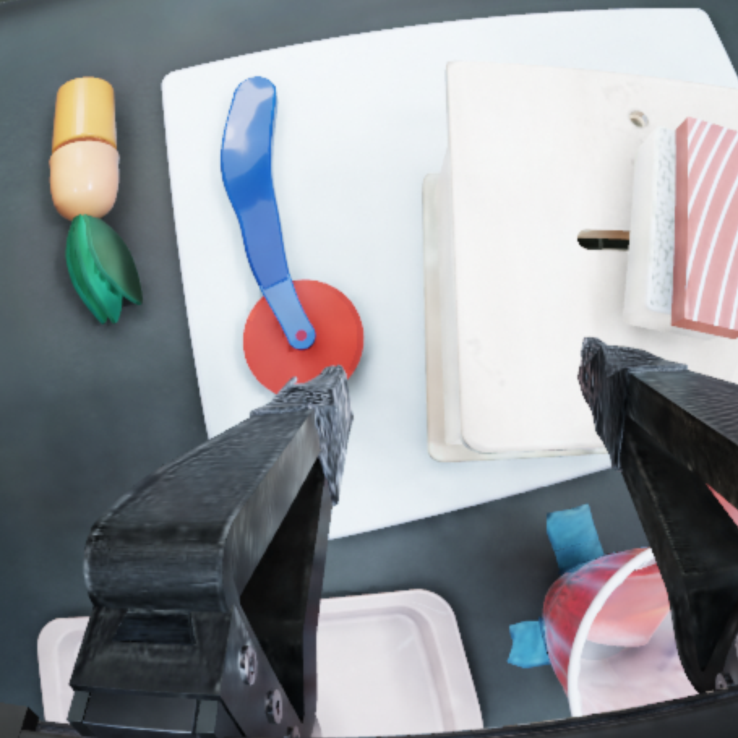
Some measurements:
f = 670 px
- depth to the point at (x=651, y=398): 106 millimeters
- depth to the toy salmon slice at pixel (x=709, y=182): 195 millimeters
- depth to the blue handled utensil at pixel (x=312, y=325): 318 millimeters
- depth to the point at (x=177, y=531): 78 millimeters
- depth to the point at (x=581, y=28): 365 millimeters
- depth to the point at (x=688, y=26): 367 millimeters
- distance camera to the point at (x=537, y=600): 314 millimeters
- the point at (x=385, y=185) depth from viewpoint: 344 millimeters
